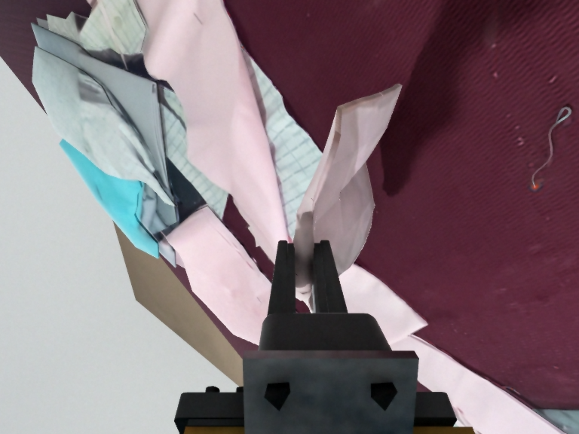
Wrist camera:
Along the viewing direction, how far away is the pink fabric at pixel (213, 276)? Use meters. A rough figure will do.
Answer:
Roughly 0.50 m.
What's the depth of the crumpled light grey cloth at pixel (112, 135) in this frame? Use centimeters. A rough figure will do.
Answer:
43 cm from the camera.
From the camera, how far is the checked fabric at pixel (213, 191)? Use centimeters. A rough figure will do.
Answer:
I'd say 42 cm.
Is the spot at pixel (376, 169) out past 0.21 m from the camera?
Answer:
yes
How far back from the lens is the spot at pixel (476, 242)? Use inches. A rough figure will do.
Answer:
10 in, roughly.
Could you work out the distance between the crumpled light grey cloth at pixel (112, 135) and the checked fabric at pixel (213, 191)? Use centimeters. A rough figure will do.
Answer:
Looks like 15 cm.
